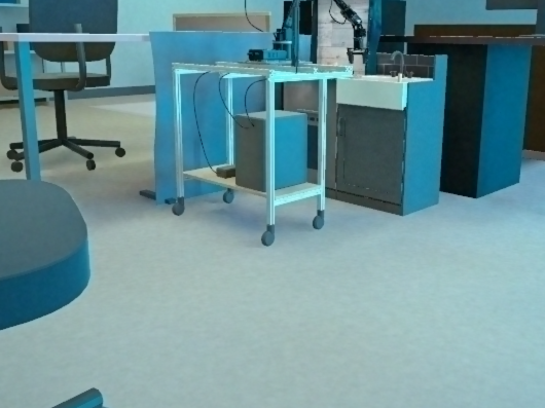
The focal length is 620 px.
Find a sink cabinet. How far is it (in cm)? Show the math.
Location: (383, 162)
Opposite edges: (368, 196), (372, 106)
Size in pixels = √((372 − 368)² + (196 − 106)²) = 90 px
Actual size ≈ 37.7 cm
Depth = focal length × actual size ÷ size in pixels = 620 × 37.7 ÷ 90 = 259.7 cm
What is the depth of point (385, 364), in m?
1.38
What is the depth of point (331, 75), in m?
2.24
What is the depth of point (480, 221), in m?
2.45
